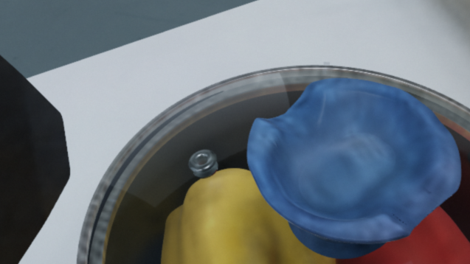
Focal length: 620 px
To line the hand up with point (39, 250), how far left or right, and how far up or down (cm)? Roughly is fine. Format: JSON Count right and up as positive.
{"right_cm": -11, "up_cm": -14}
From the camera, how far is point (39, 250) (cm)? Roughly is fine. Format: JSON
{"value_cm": 31}
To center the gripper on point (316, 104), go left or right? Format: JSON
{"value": "right"}
